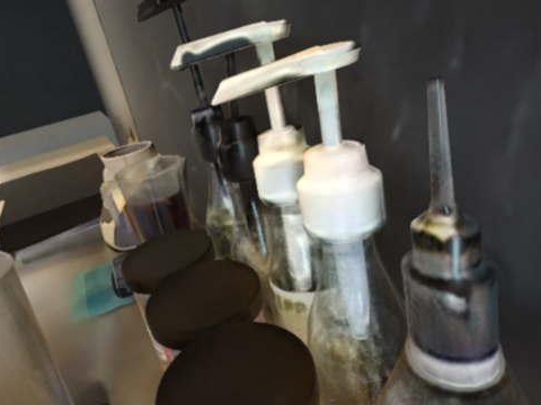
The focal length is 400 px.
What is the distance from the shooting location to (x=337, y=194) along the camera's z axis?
19.6 centimetres

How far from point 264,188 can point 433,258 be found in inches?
5.55

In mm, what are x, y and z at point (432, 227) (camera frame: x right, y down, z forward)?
(58, 9, 147)

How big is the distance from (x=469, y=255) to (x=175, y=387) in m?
0.173

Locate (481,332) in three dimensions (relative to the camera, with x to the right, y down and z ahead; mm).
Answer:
(77, 48, 151)

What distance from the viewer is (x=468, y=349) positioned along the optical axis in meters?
0.153

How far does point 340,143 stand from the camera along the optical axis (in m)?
0.204

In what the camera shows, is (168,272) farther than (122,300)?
No

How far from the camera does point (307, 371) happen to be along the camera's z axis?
0.722ft

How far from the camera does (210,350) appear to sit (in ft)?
0.817

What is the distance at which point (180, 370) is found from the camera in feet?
0.781

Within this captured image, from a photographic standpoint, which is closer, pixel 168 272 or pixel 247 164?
pixel 247 164

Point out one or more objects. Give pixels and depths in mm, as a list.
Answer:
- clear measuring jug (168,209): 671 mm

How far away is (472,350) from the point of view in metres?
0.153

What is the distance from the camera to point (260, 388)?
21.5 cm

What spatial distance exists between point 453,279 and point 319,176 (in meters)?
0.080

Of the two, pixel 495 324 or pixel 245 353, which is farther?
pixel 245 353

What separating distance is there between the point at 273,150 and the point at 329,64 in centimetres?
9.1
